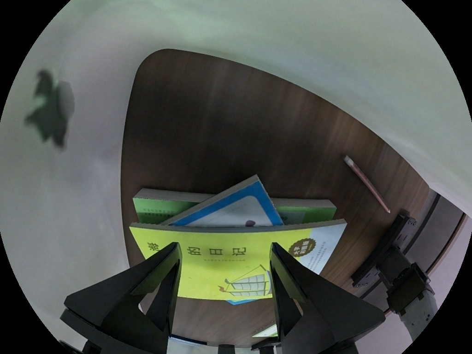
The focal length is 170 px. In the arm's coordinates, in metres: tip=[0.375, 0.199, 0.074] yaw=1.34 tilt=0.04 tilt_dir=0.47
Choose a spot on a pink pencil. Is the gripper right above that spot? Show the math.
Pink pencil: at (368, 183)
Spot straight below the gripper: (226, 213)
Error right in the picture ≈ 0.187 m
Error up in the picture ≈ 0.012 m
Picture right, in the arm's axes = (cos(yaw), sin(yaw)) = (cos(1.34), sin(1.34)) = (0.229, 0.973)
Picture up, in the arm's axes = (-sin(yaw), cos(yaw)) = (-0.973, 0.229)
Move = error right * picture right + error up * picture up = 0.187 * (0.229, 0.973) + 0.012 * (-0.973, 0.229) = (0.031, 0.185) m
Target = tip + move = (0.375, 0.199) + (0.031, 0.185) = (0.406, 0.384) m
Distance to move = sqrt(0.031^2 + 0.185^2) = 0.188 m
Lined up (within 0.02 m)? 0.188 >= 0.02, so no
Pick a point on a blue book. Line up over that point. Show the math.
Blue book: at (220, 211)
Spot straight below the gripper: (226, 213)
Error right in the picture ≈ -0.006 m
Error up in the picture ≈ 0.002 m
Picture right, in the arm's axes = (cos(yaw), sin(yaw)) = (cos(1.34), sin(1.34)) = (0.229, 0.973)
Picture up, in the arm's axes = (-sin(yaw), cos(yaw)) = (-0.973, 0.229)
Move = error right * picture right + error up * picture up = -0.006 * (0.229, 0.973) + 0.002 * (-0.973, 0.229) = (-0.003, -0.005) m
Target = tip + move = (0.375, 0.199) + (-0.003, -0.005) = (0.372, 0.194) m
Distance to move = sqrt((-0.003)^2 + (-0.005)^2) = 0.006 m
Lined up already (within 0.02 m)? 0.006 < 0.02, so yes
